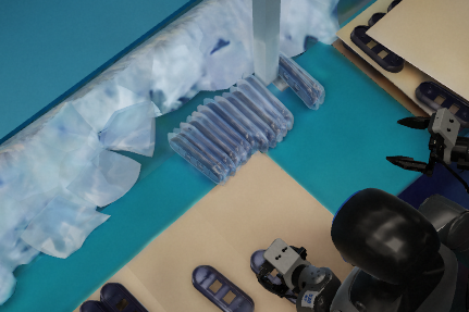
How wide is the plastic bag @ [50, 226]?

0.14 m.

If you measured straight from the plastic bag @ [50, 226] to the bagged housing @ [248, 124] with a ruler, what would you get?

0.50 m.

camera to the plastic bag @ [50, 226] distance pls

1.49 m.

